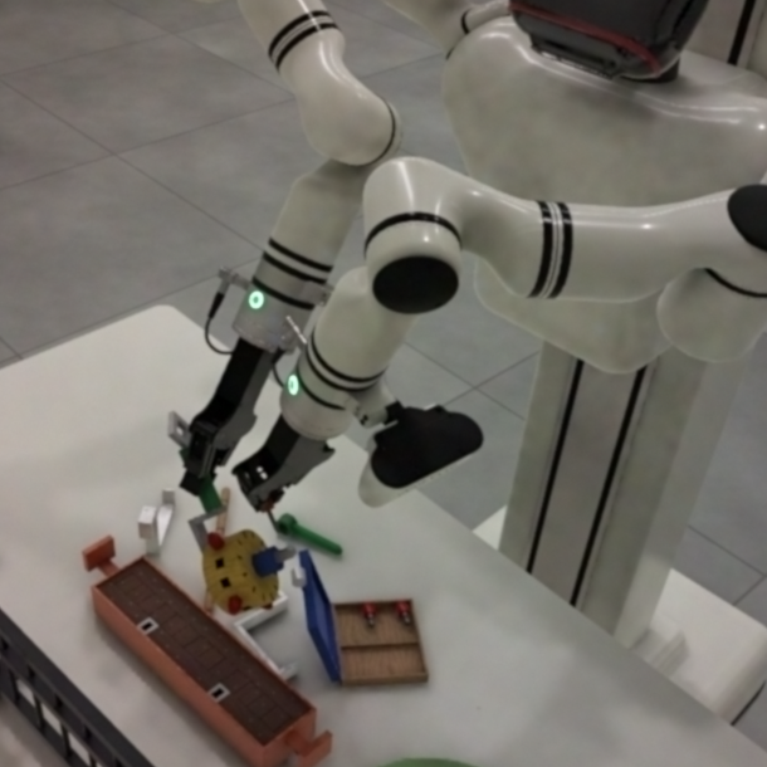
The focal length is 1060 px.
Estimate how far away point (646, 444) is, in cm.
124.6
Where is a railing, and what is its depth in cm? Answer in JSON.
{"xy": [54, 683], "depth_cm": 82.7}
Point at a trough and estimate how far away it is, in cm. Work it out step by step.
Location: (273, 704)
Edges: (171, 687), (227, 630)
Span in the image = √((227 − 171)² + (687 − 630)²) = 80 px
Physical span ≈ 7.4 cm
Distance from the camera = focal length × physical span ÷ span in the image = 1060 × 7.4 ÷ 80 = 98.0 cm
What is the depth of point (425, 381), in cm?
261.0
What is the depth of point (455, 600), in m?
1.10
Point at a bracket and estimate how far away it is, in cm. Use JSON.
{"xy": [152, 535], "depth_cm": 108.4}
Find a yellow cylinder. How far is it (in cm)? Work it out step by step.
Location: (248, 555)
Edges: (230, 535), (258, 607)
Span in the image = √((258 − 230)² + (607 − 535)²) = 77 px
Physical span ≈ 6.6 cm
Distance from the camera = focal length × physical span ÷ span in the image = 1060 × 6.6 ÷ 77 = 90.9 cm
